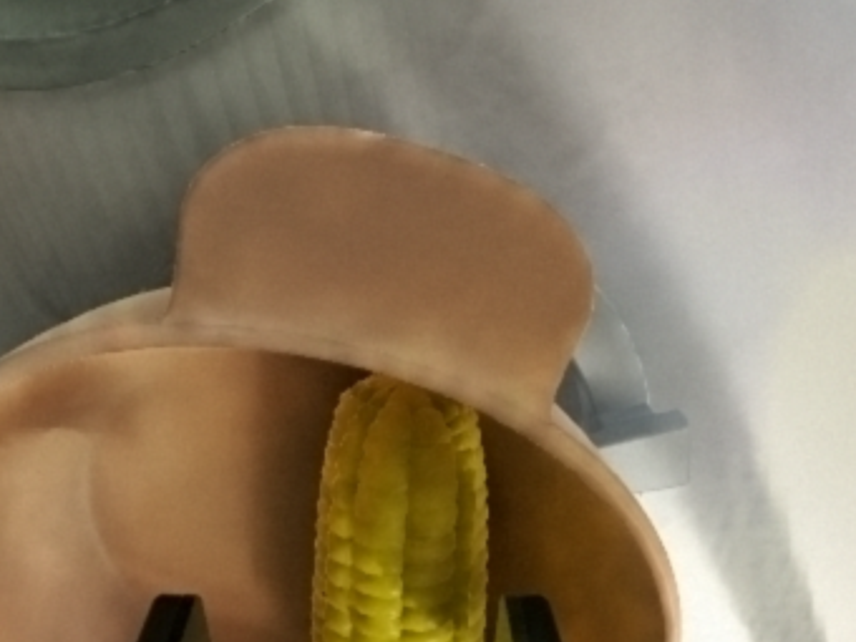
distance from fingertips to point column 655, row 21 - 13 centimetres.
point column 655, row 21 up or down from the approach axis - Up.
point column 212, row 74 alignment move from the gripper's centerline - Left 3 centimetres, up 8 centimetres.
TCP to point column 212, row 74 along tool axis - 7 centimetres.
